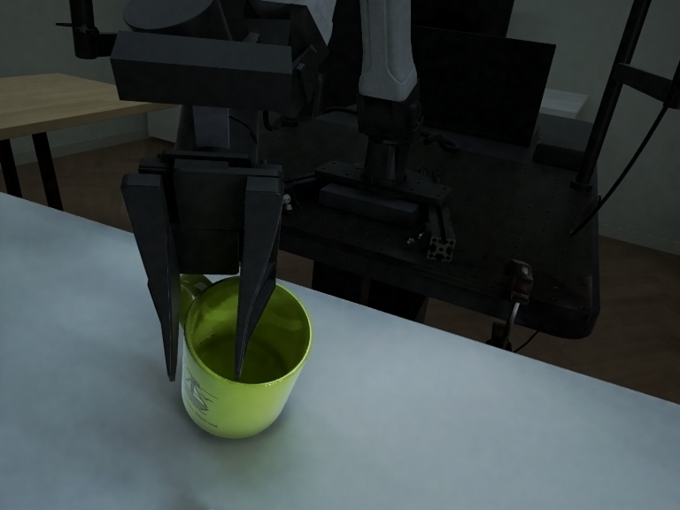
Operator: Is the distance from the camera to the spot at x=264, y=427 greater than the distance to the thin black panel @ x=480, y=90? Format: JSON
Robot: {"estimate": false}
Operator: Is the distance from the camera to the spot at x=136, y=261 greater than the distance to the spot at x=201, y=323? Format: JSON
Robot: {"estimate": true}
Operator: Is the distance from the camera to the spot at x=154, y=208 greater than the distance to the spot at x=114, y=271? Format: JSON
Robot: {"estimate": false}
Operator: Is the distance from the camera to the spot at x=250, y=274 greater than the distance to the spot at x=326, y=405? Format: JSON
Robot: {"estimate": false}
Operator: How far is the spot at x=250, y=274 away from the thin black panel @ x=480, y=90, in meters? Format: JSON
Robot: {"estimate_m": 1.111}
Operator: Please give distance of the spot at x=326, y=405 from the spot at x=201, y=323. Measure in meters. Format: JSON
Robot: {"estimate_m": 0.129}
Operator: Kindly provide the distance between the spot at x=264, y=427 and the spot at x=136, y=261. Measure in meters. Format: JSON
Robot: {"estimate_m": 0.317}
